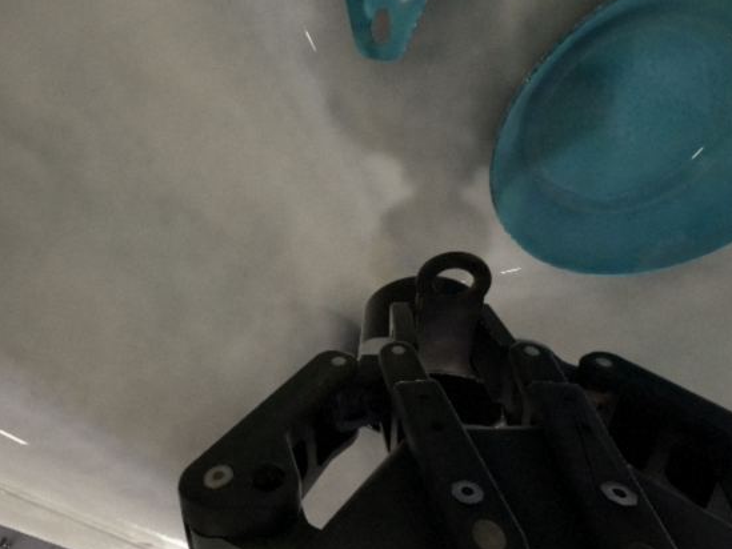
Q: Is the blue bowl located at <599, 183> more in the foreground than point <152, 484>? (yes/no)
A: no
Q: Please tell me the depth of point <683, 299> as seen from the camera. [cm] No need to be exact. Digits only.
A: 24
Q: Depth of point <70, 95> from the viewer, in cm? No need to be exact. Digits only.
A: 11
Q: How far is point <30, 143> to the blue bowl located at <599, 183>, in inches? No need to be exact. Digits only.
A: 10
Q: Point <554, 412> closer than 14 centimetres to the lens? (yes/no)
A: yes
